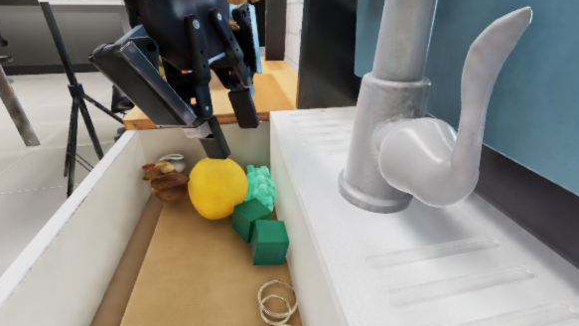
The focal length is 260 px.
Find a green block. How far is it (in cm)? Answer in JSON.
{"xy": [247, 208], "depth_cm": 27.2}
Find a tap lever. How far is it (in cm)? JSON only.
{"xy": [483, 59], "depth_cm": 8.9}
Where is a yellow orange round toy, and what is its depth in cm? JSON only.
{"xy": [205, 193], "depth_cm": 25.6}
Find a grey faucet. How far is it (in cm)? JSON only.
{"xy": [374, 170], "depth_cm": 15.1}
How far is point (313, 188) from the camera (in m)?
0.18
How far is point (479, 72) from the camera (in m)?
0.09
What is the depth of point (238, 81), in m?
0.23
